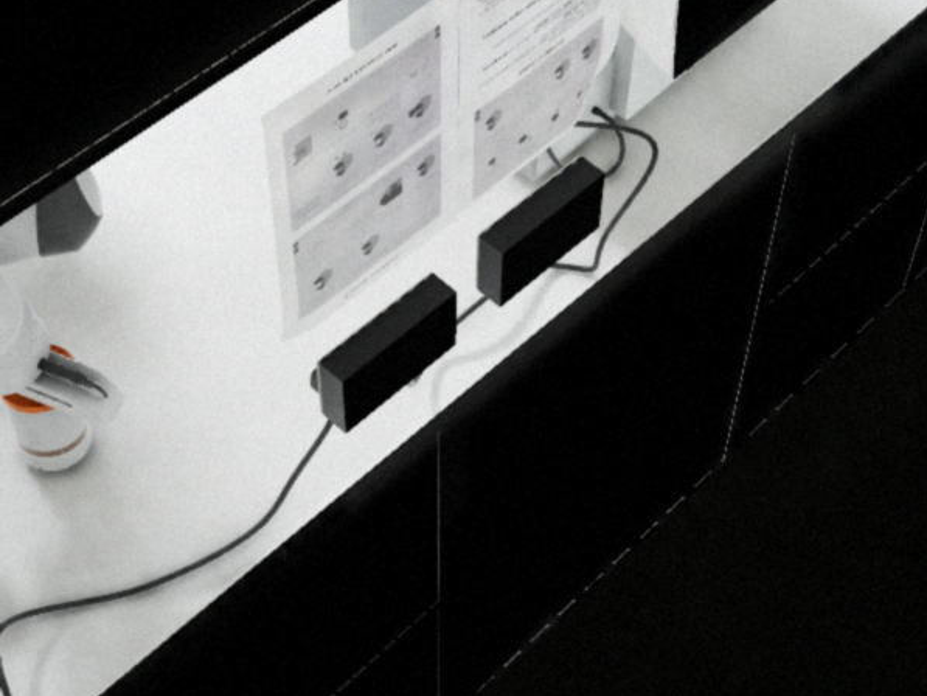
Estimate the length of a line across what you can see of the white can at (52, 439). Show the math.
Actual size ≈ 7.5 cm
Edge pixels: (14, 436), (89, 443)
Size in the image = √((89 − 14)² + (443 − 436)²) = 75 px
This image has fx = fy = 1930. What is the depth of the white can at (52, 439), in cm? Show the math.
Distance from the camera = focal length × actual size ÷ size in the image = 1930 × 7.5 ÷ 75 = 193.0 cm
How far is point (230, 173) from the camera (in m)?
2.176
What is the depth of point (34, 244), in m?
1.683
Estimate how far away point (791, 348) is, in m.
2.824
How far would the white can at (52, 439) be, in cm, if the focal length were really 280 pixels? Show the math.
Distance from the camera = focal length × actual size ÷ size in the image = 280 × 7.5 ÷ 75 = 28.0 cm
